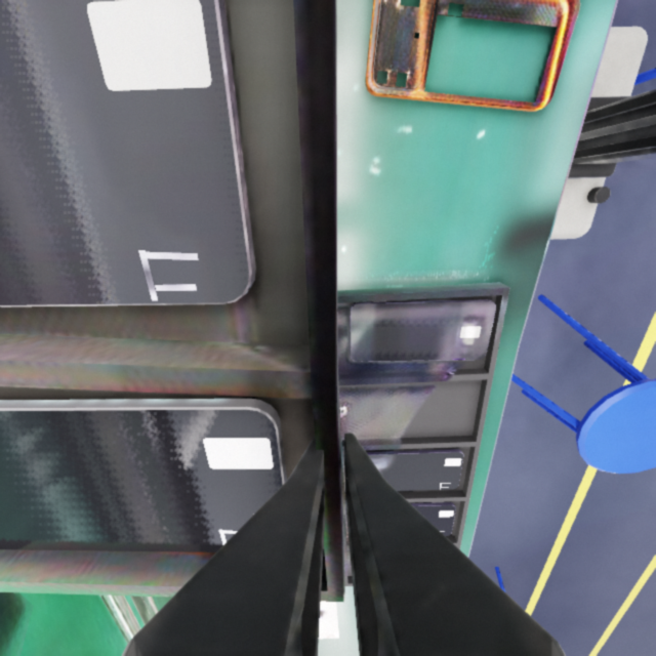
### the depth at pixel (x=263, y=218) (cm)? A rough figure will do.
~8 cm

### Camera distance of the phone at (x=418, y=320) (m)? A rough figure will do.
~0.35 m

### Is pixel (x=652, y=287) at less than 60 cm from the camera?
No

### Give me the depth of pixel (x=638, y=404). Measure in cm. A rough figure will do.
~75 cm

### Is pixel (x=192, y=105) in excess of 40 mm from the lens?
Yes

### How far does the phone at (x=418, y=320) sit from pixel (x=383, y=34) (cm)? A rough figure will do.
~26 cm

